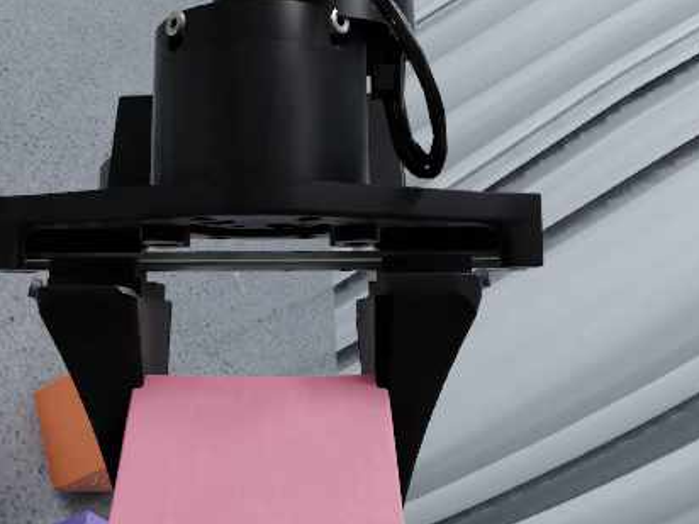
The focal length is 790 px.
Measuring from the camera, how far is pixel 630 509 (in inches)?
22.43

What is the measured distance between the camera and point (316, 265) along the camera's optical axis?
0.201m

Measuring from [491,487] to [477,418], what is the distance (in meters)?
0.077

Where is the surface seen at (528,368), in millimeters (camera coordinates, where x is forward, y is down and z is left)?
(722, 100, -167)

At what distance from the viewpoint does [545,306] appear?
76.3cm

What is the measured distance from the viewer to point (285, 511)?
15.5cm

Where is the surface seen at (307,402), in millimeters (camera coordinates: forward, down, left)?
(180, 32, 9)

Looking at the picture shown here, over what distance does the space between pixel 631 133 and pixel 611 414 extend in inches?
14.63

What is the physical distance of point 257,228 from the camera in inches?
8.62

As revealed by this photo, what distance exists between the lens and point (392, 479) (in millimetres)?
163

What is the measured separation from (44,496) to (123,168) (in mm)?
264

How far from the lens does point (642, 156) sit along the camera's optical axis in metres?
0.823

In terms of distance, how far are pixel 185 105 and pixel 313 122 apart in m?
0.030

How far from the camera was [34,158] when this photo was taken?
55.2 cm

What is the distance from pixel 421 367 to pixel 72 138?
19.85 inches

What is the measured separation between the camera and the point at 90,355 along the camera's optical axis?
7.00 inches

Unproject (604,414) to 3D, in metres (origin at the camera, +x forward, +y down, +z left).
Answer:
(0.638, 0.129, -0.216)
